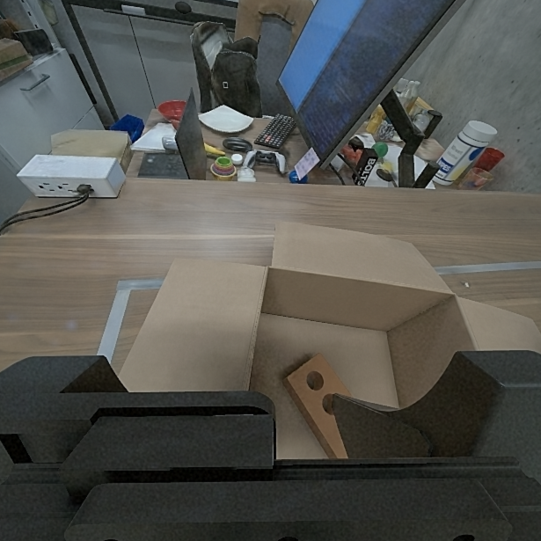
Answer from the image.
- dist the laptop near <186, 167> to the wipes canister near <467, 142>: 40 in
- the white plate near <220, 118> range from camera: 40 in
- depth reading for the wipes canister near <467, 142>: 31 in
